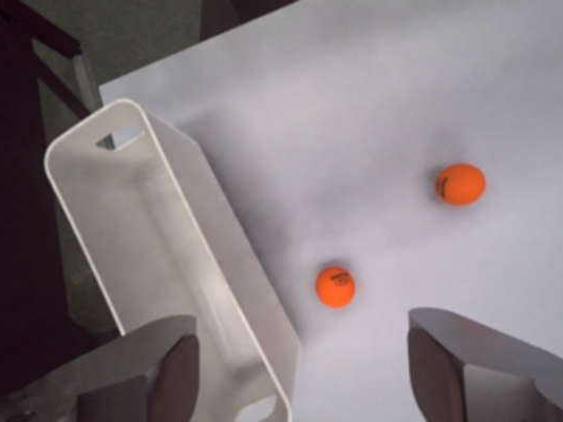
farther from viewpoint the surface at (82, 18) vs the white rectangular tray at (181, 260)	the surface at (82, 18)
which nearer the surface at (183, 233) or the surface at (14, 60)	the surface at (183, 233)
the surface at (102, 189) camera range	23.7 centimeters
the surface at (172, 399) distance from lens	7.5 centimeters
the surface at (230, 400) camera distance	22.7 centimeters
